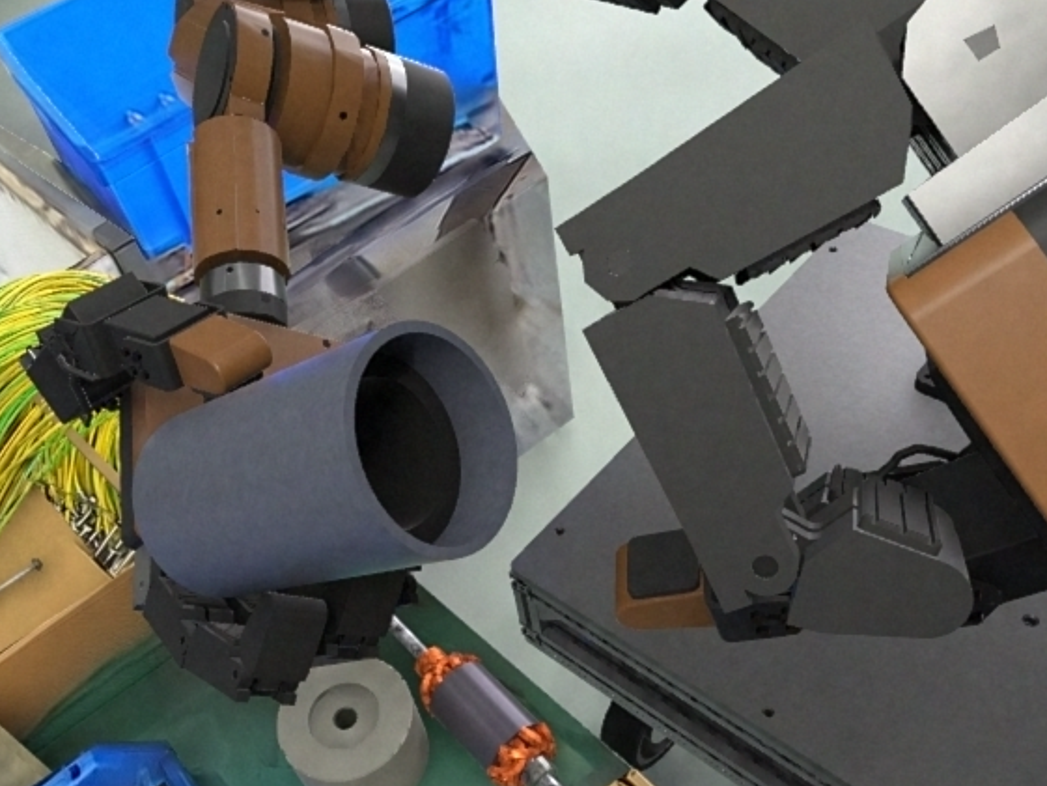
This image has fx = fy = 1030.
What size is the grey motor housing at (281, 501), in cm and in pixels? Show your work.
Physical size ≈ 13.7 cm
Opposite edges: (151, 556), (507, 407)
Size in pixels = √((507 - 151)² + (556 - 407)²) = 386 px
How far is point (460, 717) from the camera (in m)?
0.630
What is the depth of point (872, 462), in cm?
95.7
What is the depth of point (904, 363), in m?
1.021
